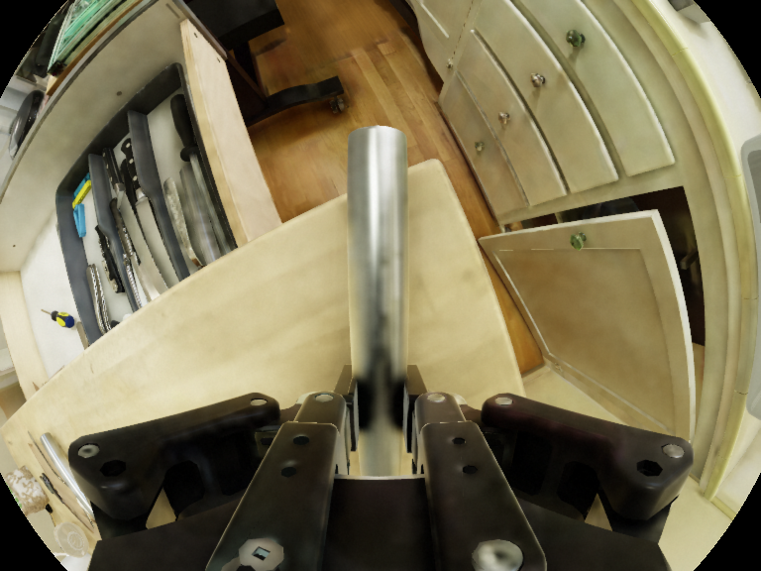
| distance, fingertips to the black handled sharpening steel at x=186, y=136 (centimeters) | 37.0 |
